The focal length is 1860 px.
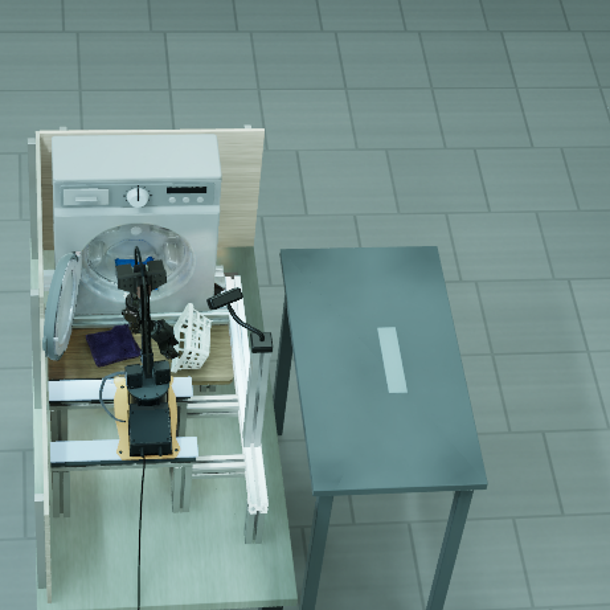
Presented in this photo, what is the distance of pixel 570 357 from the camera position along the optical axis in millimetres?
5729

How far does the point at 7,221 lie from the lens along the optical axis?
5907 mm

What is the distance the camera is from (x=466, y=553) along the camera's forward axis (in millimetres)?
5207

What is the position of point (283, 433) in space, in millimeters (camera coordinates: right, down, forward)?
(-62, 375, 5437)

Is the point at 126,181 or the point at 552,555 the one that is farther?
the point at 552,555

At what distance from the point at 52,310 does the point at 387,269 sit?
3.590 ft

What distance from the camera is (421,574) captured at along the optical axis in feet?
16.88

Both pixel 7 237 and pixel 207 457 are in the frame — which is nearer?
pixel 207 457

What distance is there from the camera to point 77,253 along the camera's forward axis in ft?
14.17

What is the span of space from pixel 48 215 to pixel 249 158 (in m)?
0.54

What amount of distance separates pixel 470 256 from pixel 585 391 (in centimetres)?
62.8

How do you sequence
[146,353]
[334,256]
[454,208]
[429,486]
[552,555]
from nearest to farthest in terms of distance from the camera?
[146,353] → [429,486] → [334,256] → [552,555] → [454,208]

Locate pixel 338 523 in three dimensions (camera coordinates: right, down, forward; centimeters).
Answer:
(9.3, 61.6, 523.9)

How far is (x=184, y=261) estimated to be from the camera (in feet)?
14.49

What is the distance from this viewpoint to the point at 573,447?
5493 millimetres

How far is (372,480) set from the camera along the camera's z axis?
4429 millimetres

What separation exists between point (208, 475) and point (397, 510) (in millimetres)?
1184
